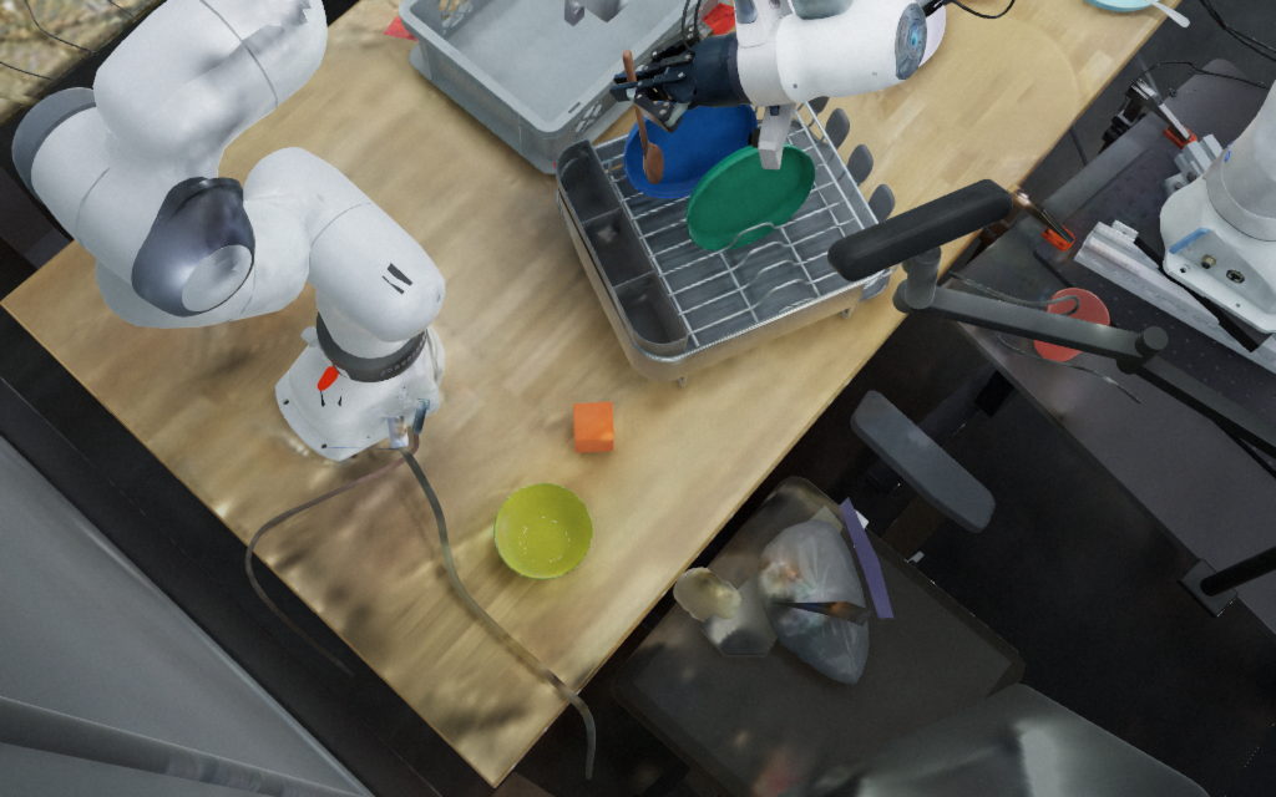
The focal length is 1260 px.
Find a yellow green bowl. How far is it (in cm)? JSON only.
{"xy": [528, 532], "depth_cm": 158.4}
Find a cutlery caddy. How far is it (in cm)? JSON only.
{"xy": [634, 303], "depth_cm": 161.0}
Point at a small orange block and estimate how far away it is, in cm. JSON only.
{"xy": [598, 420], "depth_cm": 158.5}
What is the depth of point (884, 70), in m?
1.204
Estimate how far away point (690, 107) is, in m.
1.343
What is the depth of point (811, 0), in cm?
121.3
